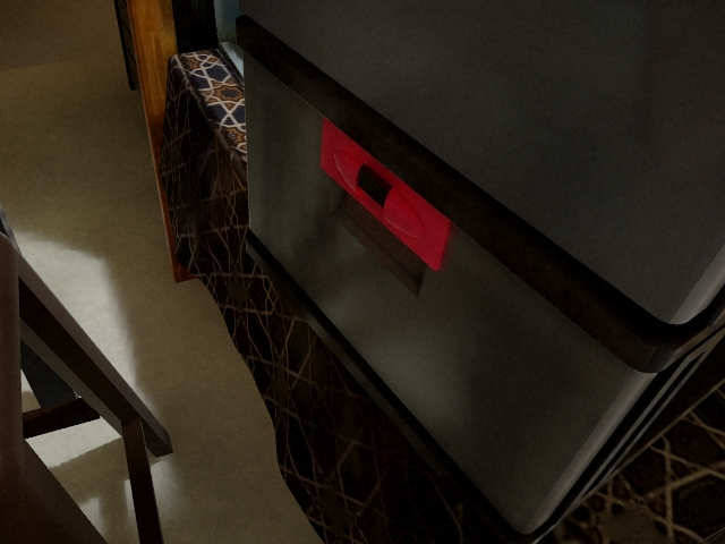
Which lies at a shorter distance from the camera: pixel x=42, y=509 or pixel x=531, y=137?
Pixel x=531, y=137
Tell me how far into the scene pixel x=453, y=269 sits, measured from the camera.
29 centimeters
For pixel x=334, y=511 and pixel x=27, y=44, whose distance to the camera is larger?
Pixel x=27, y=44
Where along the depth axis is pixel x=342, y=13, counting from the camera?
28 centimeters
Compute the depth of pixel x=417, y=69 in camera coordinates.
25 centimeters
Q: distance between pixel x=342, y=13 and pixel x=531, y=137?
12 centimeters
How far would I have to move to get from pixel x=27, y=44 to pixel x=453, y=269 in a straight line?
176 centimeters
